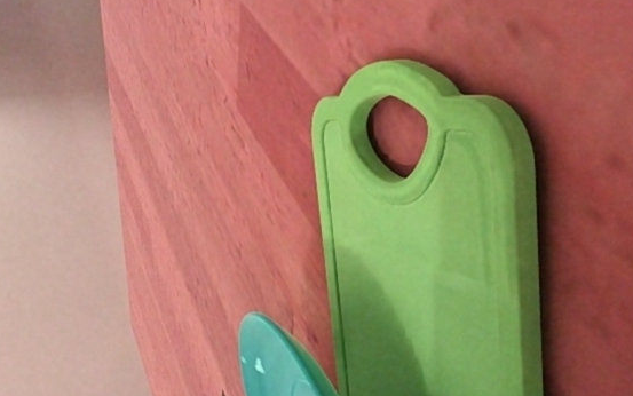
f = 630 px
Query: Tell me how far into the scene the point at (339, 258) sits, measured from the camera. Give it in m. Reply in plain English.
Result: The distance from the camera to the point at (339, 258) is 0.187 meters.
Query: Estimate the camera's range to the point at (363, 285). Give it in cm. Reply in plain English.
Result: The point at (363, 285) is at a depth of 17.5 centimeters.
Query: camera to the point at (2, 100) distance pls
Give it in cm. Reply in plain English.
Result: Looking through the camera, the point at (2, 100) is about 147.0 centimeters away.
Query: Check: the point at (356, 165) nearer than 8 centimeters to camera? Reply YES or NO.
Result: NO.
